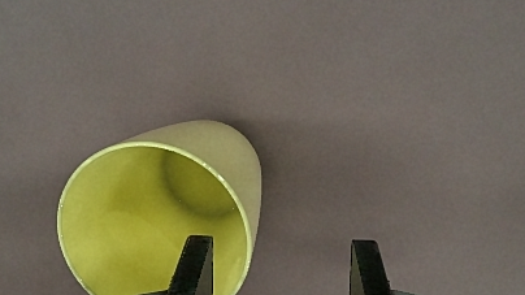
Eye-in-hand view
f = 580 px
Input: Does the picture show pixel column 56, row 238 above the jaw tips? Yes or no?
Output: Yes
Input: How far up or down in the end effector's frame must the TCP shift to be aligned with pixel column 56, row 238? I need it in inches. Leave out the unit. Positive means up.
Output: -2.1
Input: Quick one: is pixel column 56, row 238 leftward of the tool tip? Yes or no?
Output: Yes
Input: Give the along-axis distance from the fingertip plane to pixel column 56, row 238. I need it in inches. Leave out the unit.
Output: 5.6
